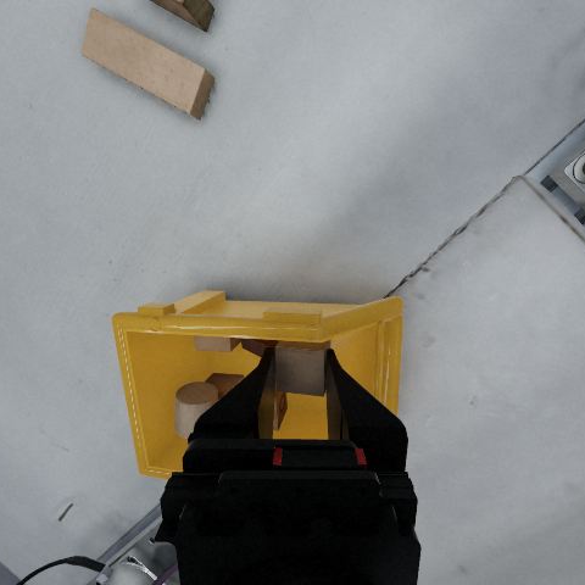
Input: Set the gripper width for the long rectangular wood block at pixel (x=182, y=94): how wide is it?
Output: 3.0 centimetres
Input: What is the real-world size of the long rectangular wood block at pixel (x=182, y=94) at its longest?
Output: 9.2 centimetres
